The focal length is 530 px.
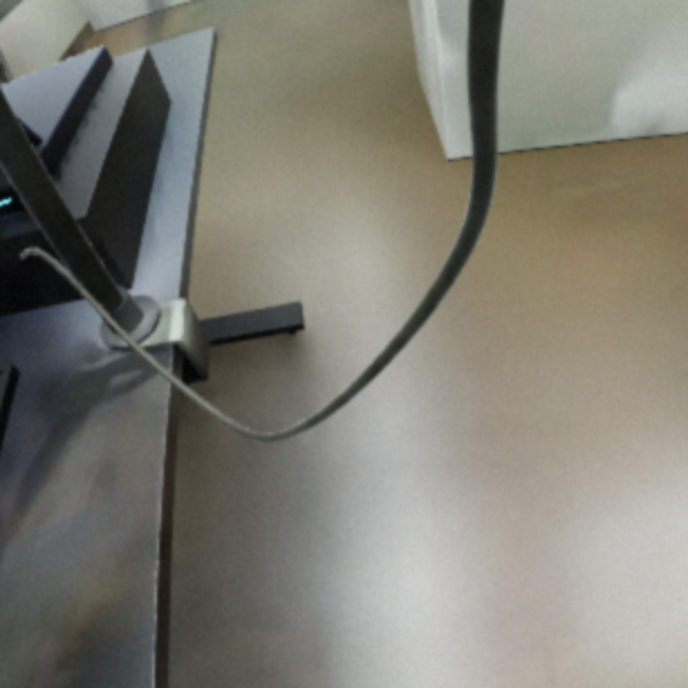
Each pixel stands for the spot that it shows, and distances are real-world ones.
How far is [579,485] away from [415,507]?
0.35 m

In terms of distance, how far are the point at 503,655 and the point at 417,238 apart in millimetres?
1088

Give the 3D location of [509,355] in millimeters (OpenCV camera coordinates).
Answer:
(395, 35, 1240)

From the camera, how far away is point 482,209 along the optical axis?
0.376 ft

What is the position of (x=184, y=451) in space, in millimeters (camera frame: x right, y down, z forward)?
(-370, 264, 1221)

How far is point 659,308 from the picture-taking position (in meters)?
1.23

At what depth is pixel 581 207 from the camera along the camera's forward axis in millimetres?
1461

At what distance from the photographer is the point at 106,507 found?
1.138 ft

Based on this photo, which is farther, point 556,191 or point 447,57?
point 556,191

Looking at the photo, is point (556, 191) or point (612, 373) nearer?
point (612, 373)

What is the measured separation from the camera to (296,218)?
162.1 centimetres

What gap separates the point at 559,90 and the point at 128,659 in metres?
1.71

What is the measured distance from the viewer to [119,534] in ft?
1.10

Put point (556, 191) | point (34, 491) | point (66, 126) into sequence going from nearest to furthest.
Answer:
point (34, 491) < point (66, 126) < point (556, 191)

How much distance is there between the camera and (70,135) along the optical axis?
0.46 m

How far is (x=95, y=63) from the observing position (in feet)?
1.70

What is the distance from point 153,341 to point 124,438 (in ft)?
0.28

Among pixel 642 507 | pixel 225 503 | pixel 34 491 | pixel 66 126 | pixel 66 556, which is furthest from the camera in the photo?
pixel 225 503

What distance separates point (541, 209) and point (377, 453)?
86.9 centimetres

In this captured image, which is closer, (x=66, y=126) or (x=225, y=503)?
(x=66, y=126)

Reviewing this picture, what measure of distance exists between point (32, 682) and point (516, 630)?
0.88m

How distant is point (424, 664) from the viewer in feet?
2.92

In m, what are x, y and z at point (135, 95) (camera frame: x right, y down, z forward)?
(-0.237, -0.282, 0.530)
